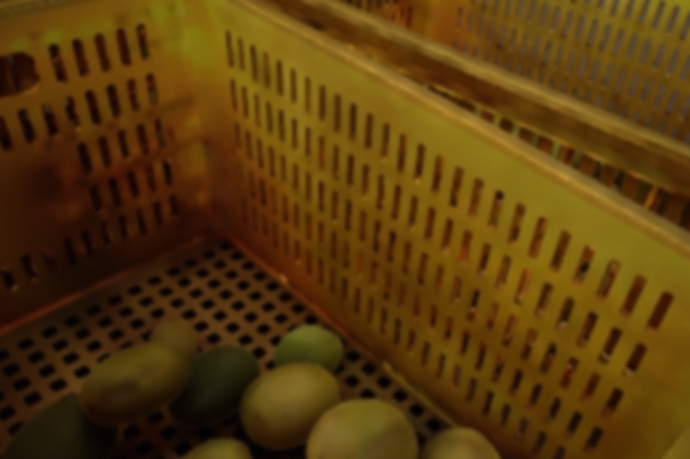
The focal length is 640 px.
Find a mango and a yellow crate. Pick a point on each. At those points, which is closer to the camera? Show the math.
Mango: at (376, 435), depth ~ 41.9 cm
Yellow crate: at (427, 5), depth ~ 80.8 cm
Compare the depths: 41.9 < 80.8
Closer: mango
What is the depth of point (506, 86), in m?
0.418
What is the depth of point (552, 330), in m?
0.395
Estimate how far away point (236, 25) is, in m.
0.482
